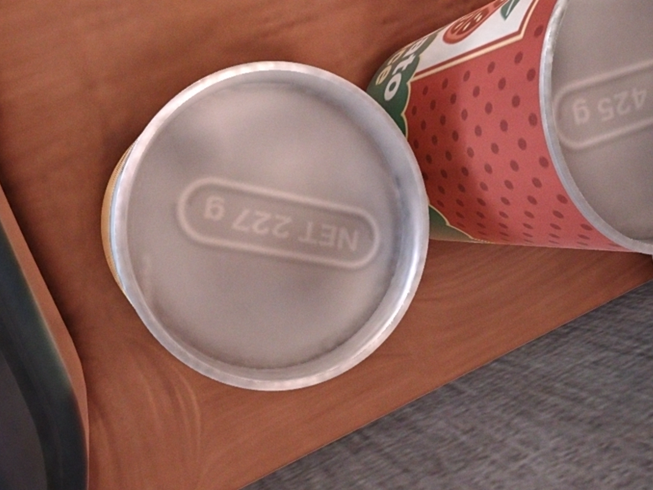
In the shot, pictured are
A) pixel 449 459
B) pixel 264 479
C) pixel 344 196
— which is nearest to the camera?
pixel 344 196

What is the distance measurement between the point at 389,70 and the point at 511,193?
0.064 meters

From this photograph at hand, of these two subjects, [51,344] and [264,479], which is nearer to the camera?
[51,344]

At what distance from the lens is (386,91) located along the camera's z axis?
0.176 meters

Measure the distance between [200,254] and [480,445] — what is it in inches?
4.16

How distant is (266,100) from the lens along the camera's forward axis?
0.129 meters

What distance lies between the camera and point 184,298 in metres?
0.124

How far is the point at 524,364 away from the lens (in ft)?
0.734

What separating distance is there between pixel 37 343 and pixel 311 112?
7.2cm

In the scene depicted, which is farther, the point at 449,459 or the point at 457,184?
the point at 449,459

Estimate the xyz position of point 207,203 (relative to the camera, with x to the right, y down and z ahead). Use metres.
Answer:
(-0.024, -0.008, 0.125)

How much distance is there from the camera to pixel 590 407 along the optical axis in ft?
0.601

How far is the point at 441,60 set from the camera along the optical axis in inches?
5.99

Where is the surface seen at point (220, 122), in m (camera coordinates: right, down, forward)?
(-0.021, -0.025, 0.125)

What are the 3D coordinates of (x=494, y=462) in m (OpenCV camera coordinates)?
(0.046, 0.059, 0.171)

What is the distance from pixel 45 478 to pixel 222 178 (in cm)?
6.7

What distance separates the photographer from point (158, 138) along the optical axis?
0.396 ft

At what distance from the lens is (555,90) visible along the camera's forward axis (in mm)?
126

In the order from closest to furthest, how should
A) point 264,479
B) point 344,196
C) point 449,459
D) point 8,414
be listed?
point 8,414 → point 344,196 → point 449,459 → point 264,479

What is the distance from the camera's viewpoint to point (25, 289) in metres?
0.122

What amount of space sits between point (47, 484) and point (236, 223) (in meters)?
0.062

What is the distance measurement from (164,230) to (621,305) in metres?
0.196

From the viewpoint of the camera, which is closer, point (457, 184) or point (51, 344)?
point (51, 344)
